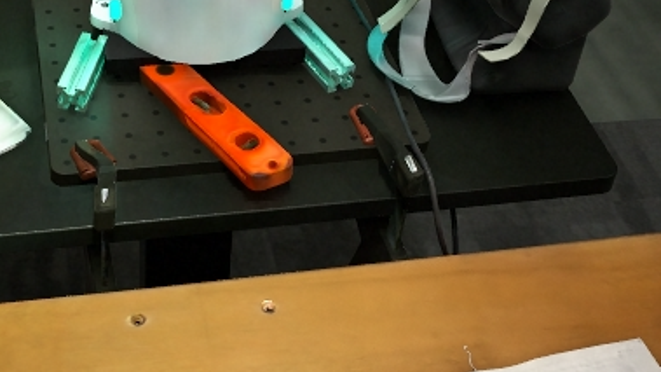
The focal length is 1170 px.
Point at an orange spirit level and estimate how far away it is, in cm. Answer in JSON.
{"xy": [197, 112], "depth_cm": 94.2}
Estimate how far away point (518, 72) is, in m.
0.999
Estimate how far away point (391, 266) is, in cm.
74.9
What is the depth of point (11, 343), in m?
0.690
